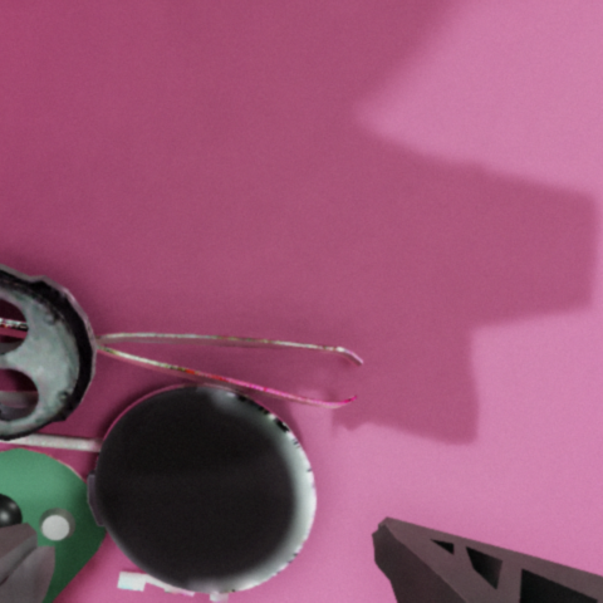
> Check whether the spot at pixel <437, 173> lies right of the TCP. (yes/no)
Yes.
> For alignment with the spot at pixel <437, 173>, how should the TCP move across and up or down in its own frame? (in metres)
0.039 metres to the right; 0.055 metres up.
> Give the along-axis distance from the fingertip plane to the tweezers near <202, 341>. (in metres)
0.023 metres.
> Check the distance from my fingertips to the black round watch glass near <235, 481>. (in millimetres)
21 millimetres.
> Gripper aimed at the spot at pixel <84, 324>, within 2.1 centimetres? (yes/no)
No.
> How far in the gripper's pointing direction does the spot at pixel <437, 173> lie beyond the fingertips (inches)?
1.1 inches.
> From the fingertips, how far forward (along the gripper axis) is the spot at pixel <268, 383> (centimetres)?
2.7 centimetres.
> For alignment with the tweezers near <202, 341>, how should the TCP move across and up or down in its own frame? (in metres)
0.002 metres to the left; 0.027 metres up.
